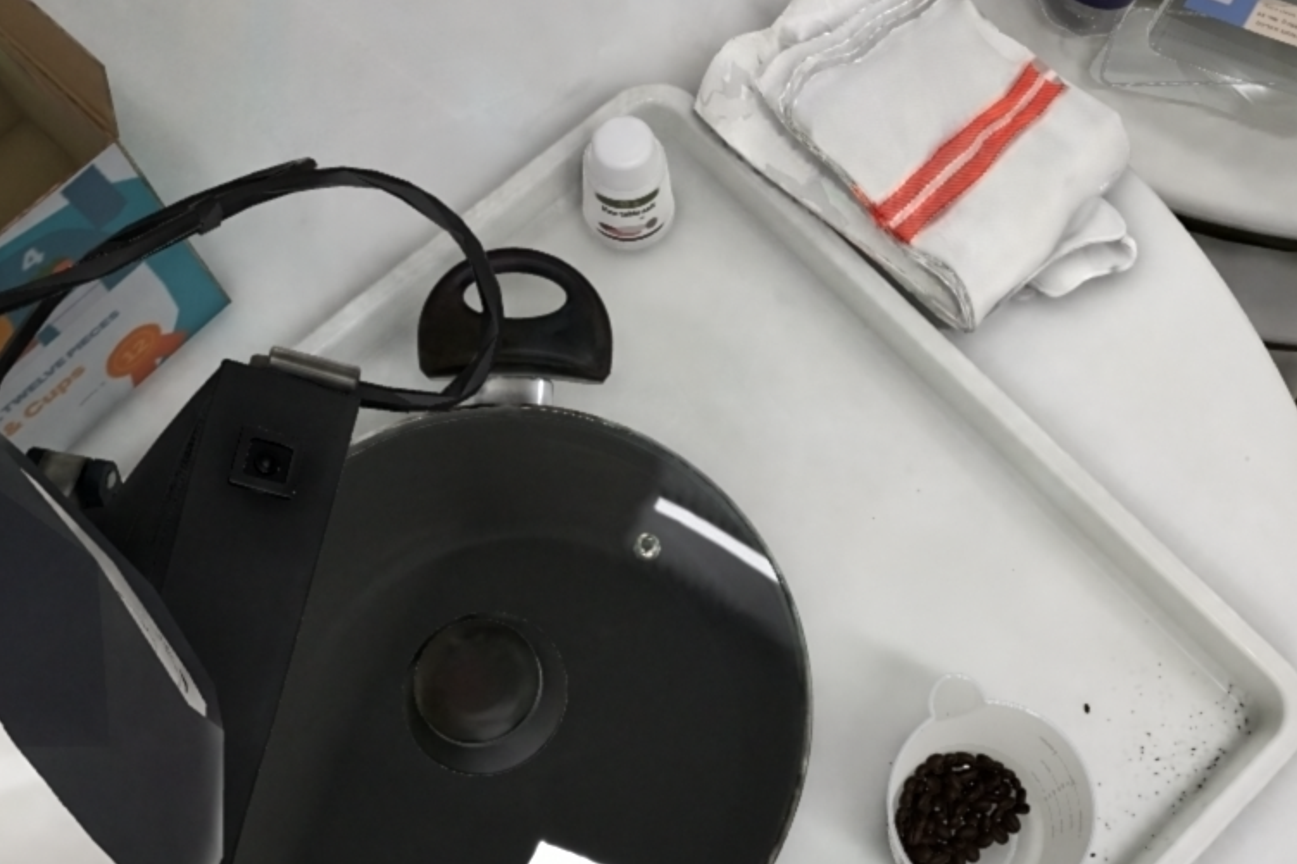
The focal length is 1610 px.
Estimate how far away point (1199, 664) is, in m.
0.743
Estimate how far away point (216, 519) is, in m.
0.394
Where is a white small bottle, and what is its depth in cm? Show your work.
Location: (632, 200)
Opposite edges: (582, 182), (668, 182)
Size in the image = 668 - 582 = 86 px
Actual size: about 4.1 cm
Depth = focal length * actual size / size in the image = 1610 * 4.1 / 86 = 76.8 cm
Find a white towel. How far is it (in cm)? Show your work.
Location: (887, 128)
Opposite edges: (781, 14), (1058, 239)
Size in the image = sqrt((1058 - 781)^2 + (239 - 14)^2) = 357 px
Actual size: about 18.0 cm
Depth = focal length * actual size / size in the image = 1610 * 18.0 / 357 = 81.2 cm
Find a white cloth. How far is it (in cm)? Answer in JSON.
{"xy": [1073, 264], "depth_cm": 80.2}
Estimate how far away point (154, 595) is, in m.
0.317
